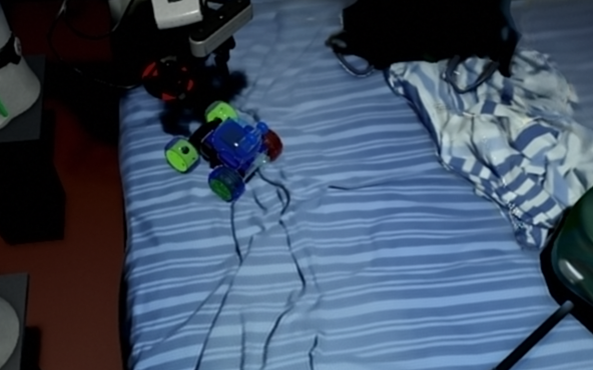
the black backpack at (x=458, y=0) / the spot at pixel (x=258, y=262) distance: 26.1 inches
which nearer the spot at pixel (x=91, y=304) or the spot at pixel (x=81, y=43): the spot at pixel (x=91, y=304)
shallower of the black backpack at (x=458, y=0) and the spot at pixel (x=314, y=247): the spot at pixel (x=314, y=247)
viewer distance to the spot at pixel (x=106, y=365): 52.1 inches
